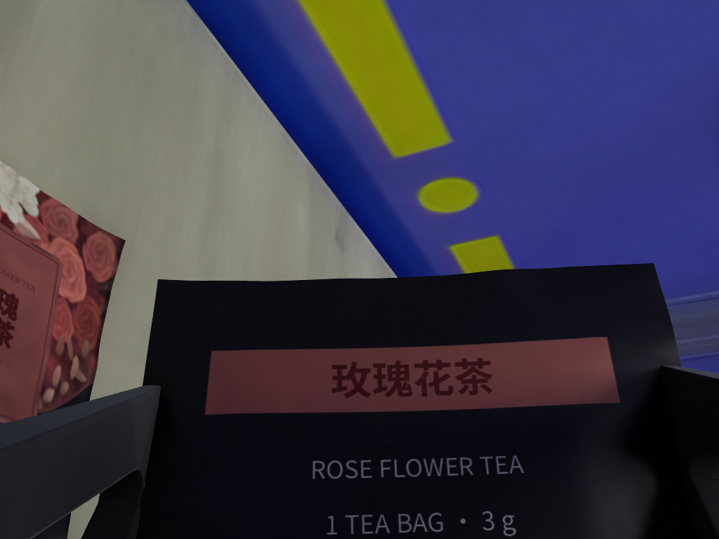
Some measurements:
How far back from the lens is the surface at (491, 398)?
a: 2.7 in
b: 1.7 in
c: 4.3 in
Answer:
c
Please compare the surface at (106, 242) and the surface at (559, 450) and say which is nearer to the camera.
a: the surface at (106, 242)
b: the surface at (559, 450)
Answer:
b
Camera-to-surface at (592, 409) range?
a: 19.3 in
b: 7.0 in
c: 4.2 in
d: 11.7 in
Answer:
c
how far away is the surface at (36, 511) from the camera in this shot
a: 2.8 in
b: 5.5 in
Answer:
a
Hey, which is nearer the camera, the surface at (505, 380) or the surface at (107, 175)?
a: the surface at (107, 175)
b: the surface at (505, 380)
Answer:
b
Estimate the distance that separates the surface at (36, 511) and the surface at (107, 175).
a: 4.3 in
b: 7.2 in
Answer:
b
